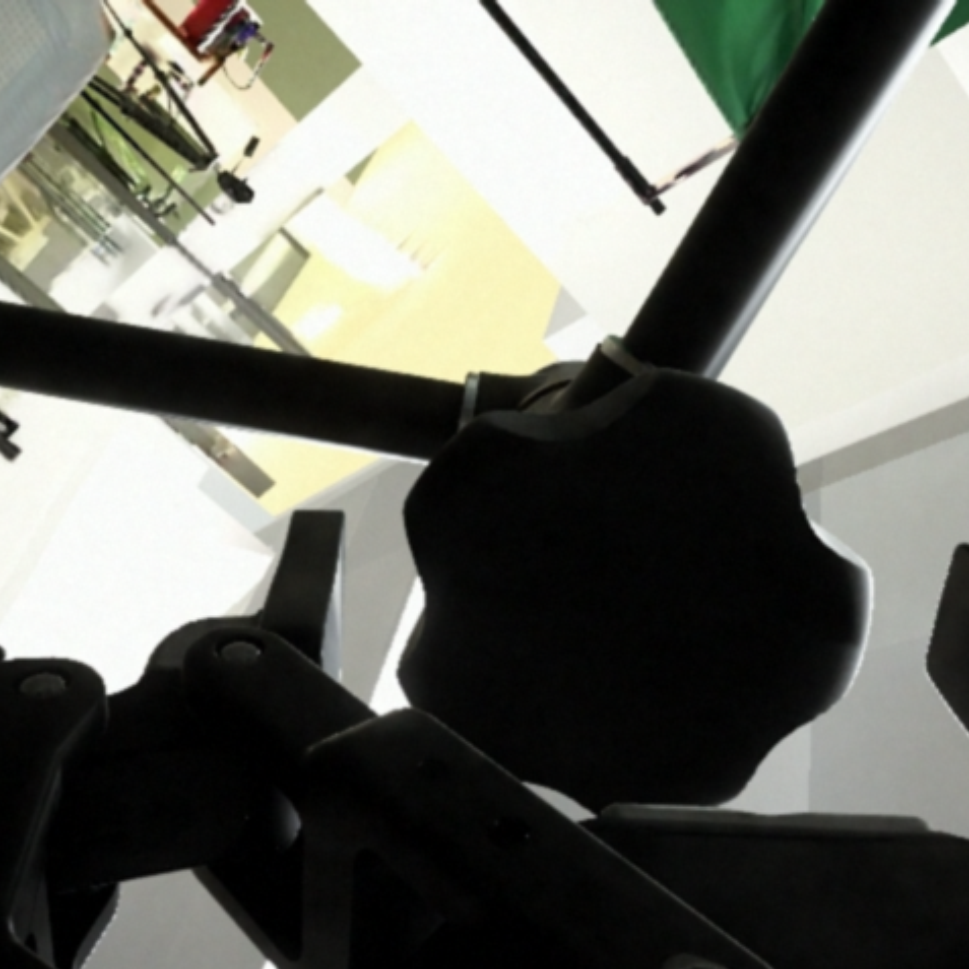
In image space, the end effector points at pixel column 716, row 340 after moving up.
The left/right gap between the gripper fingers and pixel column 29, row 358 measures 12 cm to the left.
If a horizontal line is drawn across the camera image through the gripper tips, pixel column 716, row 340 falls above it.
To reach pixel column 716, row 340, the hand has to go right.
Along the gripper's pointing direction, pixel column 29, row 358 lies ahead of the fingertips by 8 cm.
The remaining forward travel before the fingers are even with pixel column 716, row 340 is 5 cm.
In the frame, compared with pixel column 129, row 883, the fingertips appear higher.
